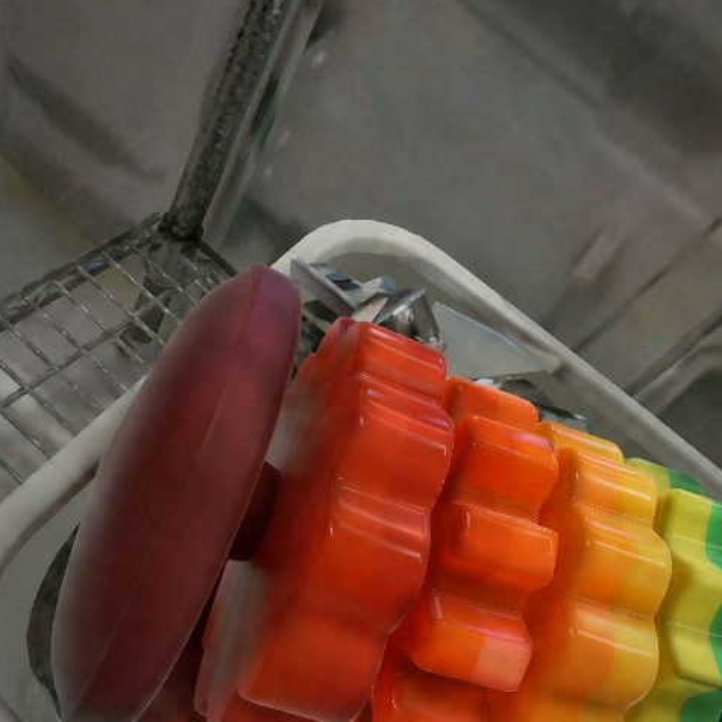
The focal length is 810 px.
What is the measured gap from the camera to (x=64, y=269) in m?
0.491

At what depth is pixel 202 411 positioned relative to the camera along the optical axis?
0.664 feet

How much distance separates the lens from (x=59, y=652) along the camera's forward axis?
0.221m

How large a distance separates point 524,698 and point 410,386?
0.096m

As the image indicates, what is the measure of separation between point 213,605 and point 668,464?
255mm

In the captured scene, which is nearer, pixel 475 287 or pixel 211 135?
pixel 475 287

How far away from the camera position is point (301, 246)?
393mm

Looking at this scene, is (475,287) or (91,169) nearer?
(475,287)

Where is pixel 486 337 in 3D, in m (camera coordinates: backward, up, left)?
(-0.427, 0.012, -0.066)

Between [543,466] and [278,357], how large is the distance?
86mm

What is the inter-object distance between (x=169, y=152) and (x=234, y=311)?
15.24 inches

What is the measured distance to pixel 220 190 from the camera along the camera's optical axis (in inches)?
22.26

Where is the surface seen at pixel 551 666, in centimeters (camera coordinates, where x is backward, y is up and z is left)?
(-22.5, -8.5, -5.3)

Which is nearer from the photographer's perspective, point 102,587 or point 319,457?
point 102,587

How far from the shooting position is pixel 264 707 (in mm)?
228

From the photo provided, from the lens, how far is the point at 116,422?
300mm

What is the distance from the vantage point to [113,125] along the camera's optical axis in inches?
23.36
